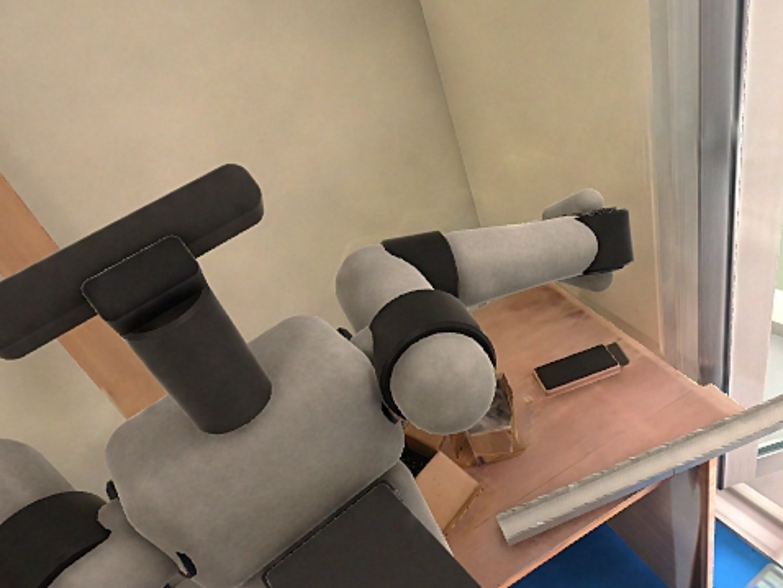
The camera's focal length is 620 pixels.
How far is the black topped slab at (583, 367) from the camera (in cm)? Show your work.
Physical size ~ 16.2 cm
Edge pixels: (537, 384), (613, 357)
Apparent size = sqrt((613 - 537)**2 + (384 - 357)**2) = 81 px
Distance = focal length * physical size / apparent size = 620 * 16.2 / 81 = 124.0 cm
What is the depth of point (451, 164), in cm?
160.9
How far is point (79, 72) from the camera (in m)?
1.085
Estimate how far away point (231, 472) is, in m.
0.421
